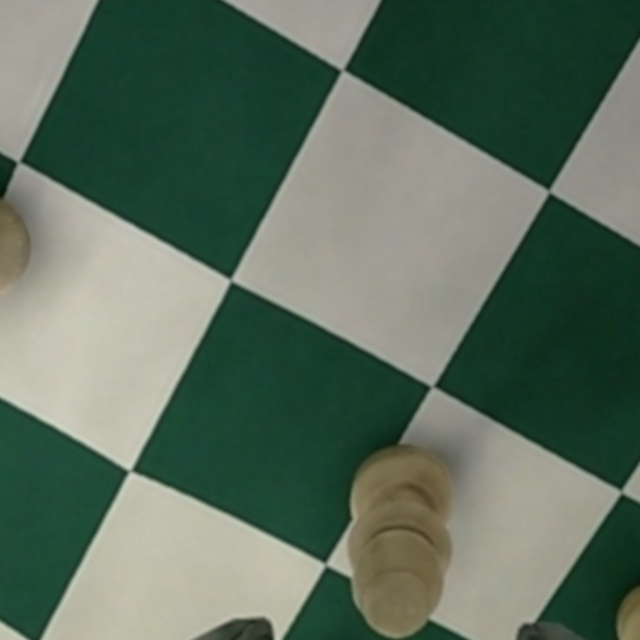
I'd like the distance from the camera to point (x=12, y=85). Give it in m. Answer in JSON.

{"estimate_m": 0.174}

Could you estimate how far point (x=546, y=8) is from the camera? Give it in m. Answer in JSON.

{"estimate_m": 0.164}

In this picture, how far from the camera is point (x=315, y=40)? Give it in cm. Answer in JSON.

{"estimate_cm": 16.7}

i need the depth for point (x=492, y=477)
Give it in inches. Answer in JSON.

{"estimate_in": 7.2}

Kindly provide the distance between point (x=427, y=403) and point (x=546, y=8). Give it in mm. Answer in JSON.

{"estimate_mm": 65}

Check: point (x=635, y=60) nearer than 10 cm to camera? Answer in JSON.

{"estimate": false}

